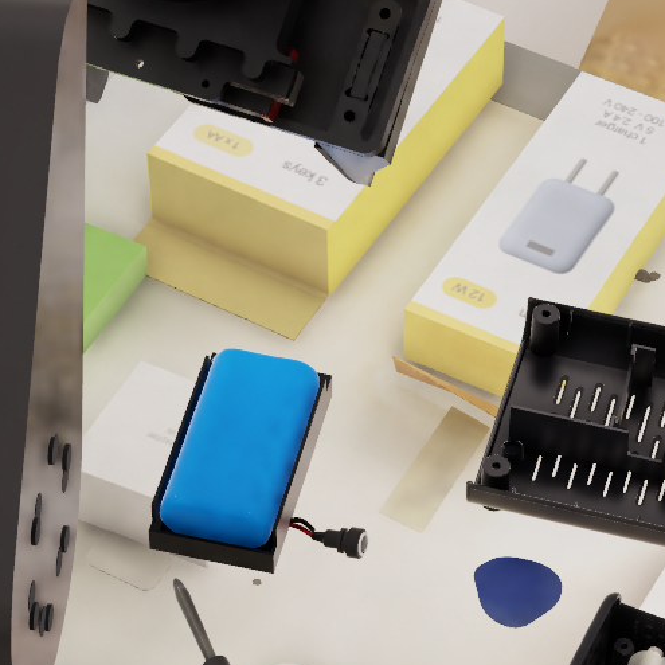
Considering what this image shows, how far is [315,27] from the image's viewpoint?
35.19 inches

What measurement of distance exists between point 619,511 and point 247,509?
0.404ft

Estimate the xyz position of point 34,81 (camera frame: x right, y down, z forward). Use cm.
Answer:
(-4.7, -4.0, 51.4)

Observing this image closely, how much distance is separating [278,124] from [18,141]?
0.378 meters

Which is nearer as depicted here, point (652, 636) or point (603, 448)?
point (652, 636)

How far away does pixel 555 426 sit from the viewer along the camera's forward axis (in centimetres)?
105.4

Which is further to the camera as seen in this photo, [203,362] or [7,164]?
[203,362]

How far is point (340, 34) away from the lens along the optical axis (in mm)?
892

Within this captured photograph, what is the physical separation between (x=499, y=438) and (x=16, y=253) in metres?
0.565

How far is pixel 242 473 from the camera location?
1.032m

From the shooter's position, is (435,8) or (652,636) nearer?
(435,8)

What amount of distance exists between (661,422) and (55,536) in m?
0.541

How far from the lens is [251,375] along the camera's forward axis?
1.059m

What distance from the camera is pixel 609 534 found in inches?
40.84

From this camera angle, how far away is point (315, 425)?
41.69 inches

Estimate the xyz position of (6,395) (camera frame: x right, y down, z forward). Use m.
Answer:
(-0.052, 0.010, 0.517)

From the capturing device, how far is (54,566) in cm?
55.9
